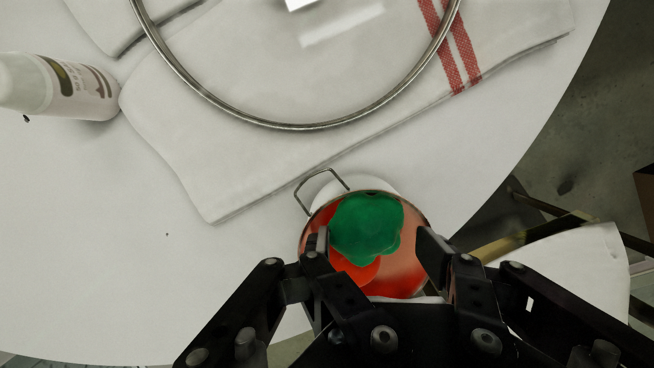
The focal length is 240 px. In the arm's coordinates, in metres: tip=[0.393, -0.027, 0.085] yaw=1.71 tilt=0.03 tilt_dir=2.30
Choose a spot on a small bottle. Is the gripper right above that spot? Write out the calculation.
Small bottle: pixel (92, 92)
Spot straight below the gripper: (362, 215)
Error right in the image ~ -0.203 m
Error up in the image ~ 0.096 m
Image right, in the arm's axes = (cos(yaw), sin(yaw)) = (cos(1.71), sin(1.71)) = (-0.139, 0.990)
Image up, in the arm's axes = (-sin(yaw), cos(yaw)) = (-0.990, -0.139)
Move = error right * image right + error up * image up = -0.203 * (-0.139, 0.990) + 0.096 * (-0.990, -0.139) = (-0.067, -0.214) m
Goal = tip + move = (0.393, -0.027) + (-0.067, -0.214) = (0.326, -0.241) m
Length of the move = sqrt((-0.067)**2 + (-0.214)**2) = 0.224 m
Lined up (within 0.02 m)? 0.224 >= 0.02, so no
